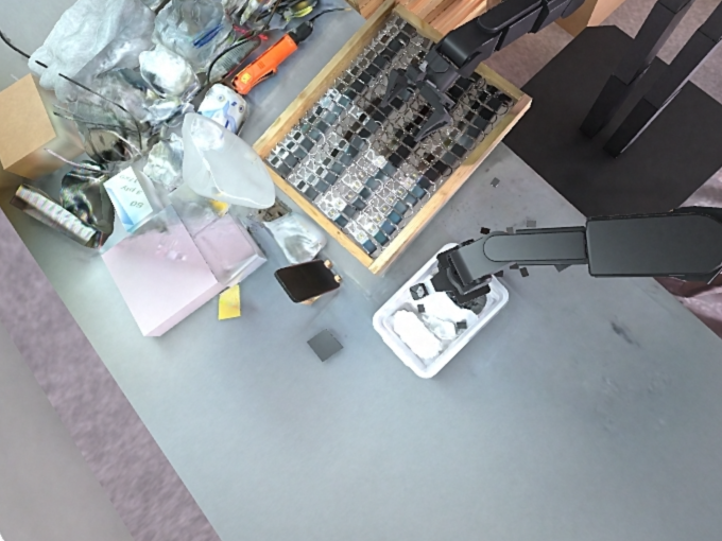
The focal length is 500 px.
Distance from the shallow wooden tray at pixel 319,215 to the translucent whitish container at pixel 212,156 (inches)? A rough figure will do.
Answer:
10
At what distance from the camera does the spot at pixel 409,90 appear (inches)? A rough figure will do.
Answer:
42
How far is the translucent whitish container at pixel 212,156 from where the picture was taken (inches)? A rough figure will do.
Answer:
40
Distance between the large pale pink box at pixel 182,273 and the spot at pixel 189,249 please
In inches, please. A rough figure will do.
Answer:
2
In three-dimensional space, how far apart are the spot at pixel 114,117 and the spot at pixel 409,90 (inches)? A rough figure will do.
Answer:
28
Compute the depth of the large pale pink box at pixel 182,273 in camera coordinates. In inches, please. A rough figure will do.
Answer:
43
